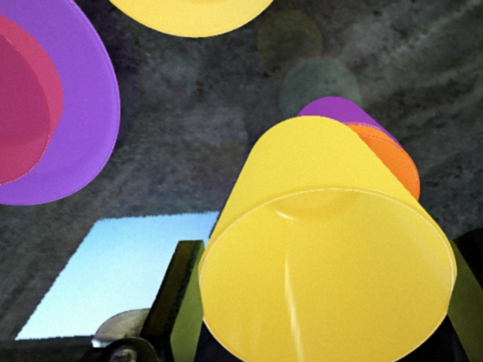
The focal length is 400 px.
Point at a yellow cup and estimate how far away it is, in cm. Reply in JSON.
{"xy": [347, 287], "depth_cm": 16.4}
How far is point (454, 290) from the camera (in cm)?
11.6
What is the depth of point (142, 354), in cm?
8.1
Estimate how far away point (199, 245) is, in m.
0.115
